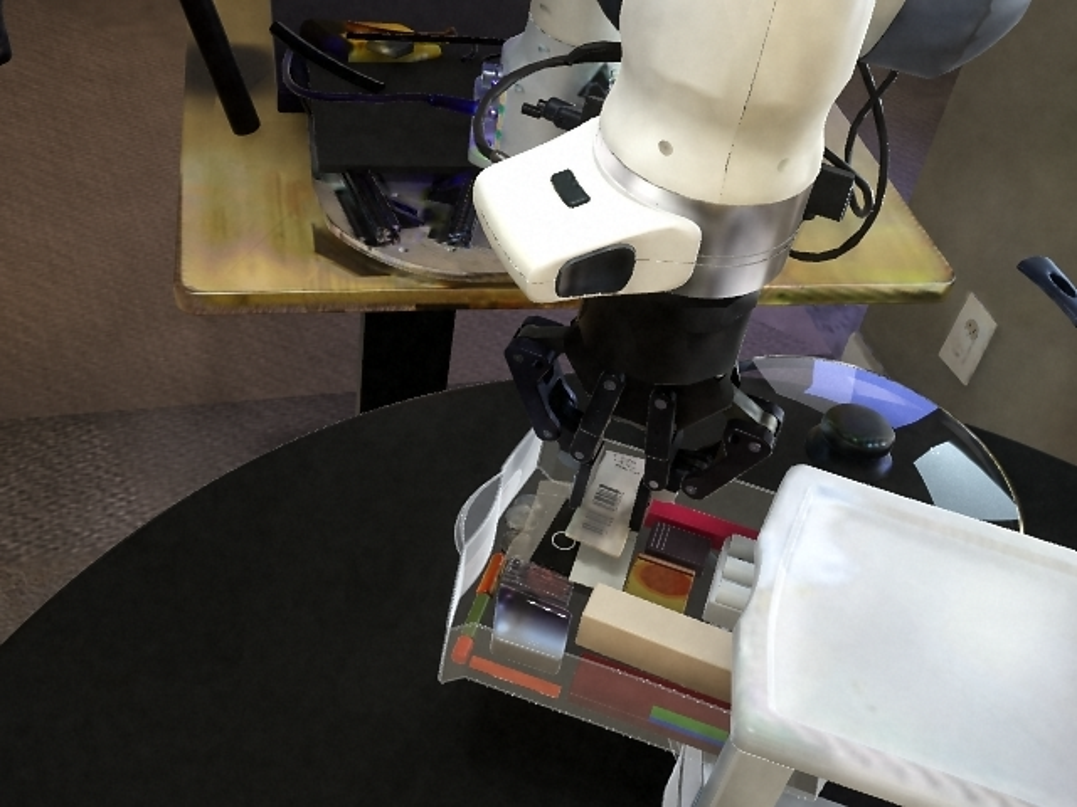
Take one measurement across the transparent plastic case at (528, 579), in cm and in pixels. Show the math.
Real span ≈ 3.7 cm
Opposite edges: (504, 571), (571, 594)
Span in the image = sqrt((571 - 504)^2 + (594 - 571)^2) = 71 px
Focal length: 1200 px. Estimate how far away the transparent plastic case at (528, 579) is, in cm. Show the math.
Depth = focal length * real span / span in the image = 1200 * 3.7 / 71 = 62.5 cm
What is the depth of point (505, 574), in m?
0.626
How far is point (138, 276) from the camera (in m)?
2.094
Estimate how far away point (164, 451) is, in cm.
181.4
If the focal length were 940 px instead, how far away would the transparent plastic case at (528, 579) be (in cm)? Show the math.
Depth = focal length * real span / span in the image = 940 * 3.7 / 71 = 49.0 cm
